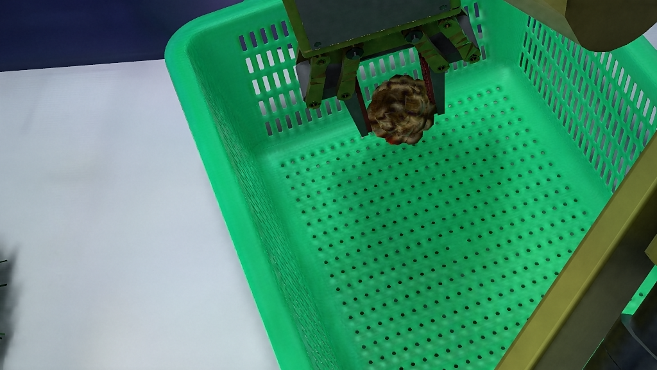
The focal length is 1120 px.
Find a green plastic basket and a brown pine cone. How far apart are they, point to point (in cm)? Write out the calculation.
Green plastic basket: pixel (210, 57), depth ≈ 73.6 cm
Brown pine cone: pixel (397, 106), depth ≈ 71.5 cm
Difference across the image ≈ 12.6 cm
Depth difference = 73.6 - 71.5 = 2.1 cm
Total distance = √(difference across the image² + depth difference²) = √(12.6² + 2.1²) = 12.8 cm
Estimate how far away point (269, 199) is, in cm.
74.9
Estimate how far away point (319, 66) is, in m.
0.644
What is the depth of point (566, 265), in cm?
27.5
